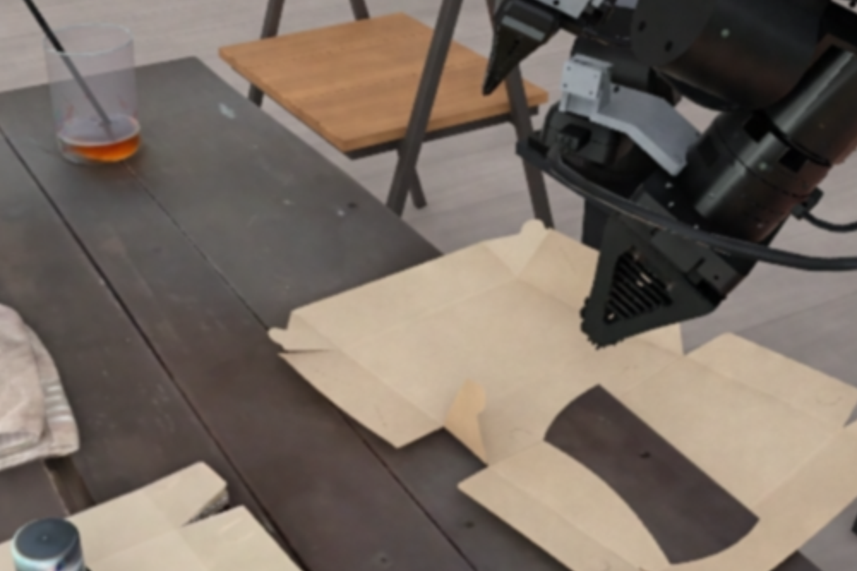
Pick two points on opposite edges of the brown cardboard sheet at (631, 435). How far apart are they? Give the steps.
True size: about 36.9 cm
Opposite edges: (343, 293), (820, 528)
Apparent size = sqrt((820 - 343)^2 + (528 - 293)^2) = 532 px
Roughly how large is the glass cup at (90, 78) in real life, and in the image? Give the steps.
True size: about 13.6 cm
Opposite edges: (87, 24), (96, 164)
Apparent size = sqrt((96 - 87)^2 + (164 - 24)^2) = 140 px
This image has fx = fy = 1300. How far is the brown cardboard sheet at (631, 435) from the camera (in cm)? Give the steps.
Distance = focal length * true size / apparent size = 1300 * 36.9 / 532 = 90.2 cm
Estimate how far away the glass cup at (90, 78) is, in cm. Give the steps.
Distance = focal length * true size / apparent size = 1300 * 13.6 / 140 = 126.3 cm
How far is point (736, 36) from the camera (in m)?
0.552
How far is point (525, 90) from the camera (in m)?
2.005
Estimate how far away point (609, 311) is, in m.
0.684
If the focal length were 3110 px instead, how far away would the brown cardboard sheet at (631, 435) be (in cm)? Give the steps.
Distance = focal length * true size / apparent size = 3110 * 36.9 / 532 = 215.7 cm
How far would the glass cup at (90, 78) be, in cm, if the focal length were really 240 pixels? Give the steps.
Distance = focal length * true size / apparent size = 240 * 13.6 / 140 = 23.3 cm
